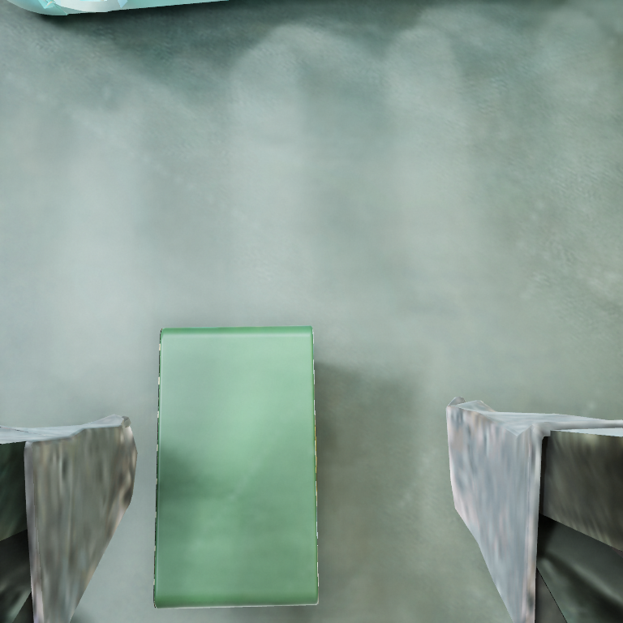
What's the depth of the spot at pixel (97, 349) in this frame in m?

I'd say 0.130 m.

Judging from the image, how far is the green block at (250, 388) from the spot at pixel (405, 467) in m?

It's about 0.047 m.

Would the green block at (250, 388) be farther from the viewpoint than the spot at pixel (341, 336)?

nope

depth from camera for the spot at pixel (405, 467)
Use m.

That's 0.127 m.

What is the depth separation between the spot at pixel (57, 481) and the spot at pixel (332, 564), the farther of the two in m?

That's about 0.053 m.

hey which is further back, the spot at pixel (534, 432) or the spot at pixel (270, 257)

The spot at pixel (270, 257) lies farther out.

